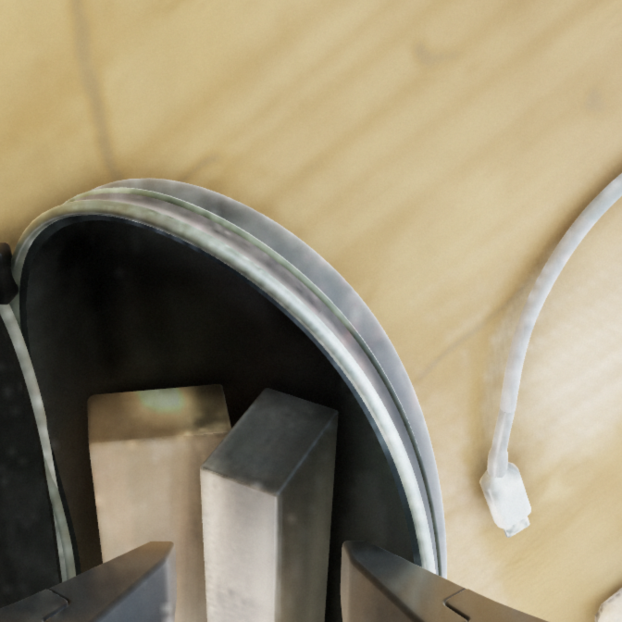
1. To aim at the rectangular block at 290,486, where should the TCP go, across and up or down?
right by 0.005 metres, up by 0.011 metres
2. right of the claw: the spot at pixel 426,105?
yes
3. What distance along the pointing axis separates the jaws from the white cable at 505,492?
around 0.070 metres
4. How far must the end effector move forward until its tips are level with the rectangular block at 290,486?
around 0.005 metres
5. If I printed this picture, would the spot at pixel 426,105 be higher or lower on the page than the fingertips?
higher
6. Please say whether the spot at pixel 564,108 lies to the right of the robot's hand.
yes
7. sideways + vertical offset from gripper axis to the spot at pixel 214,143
left by 0.007 metres, up by 0.062 metres
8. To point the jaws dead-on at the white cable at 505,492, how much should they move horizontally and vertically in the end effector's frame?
right by 0.058 metres, down by 0.024 metres
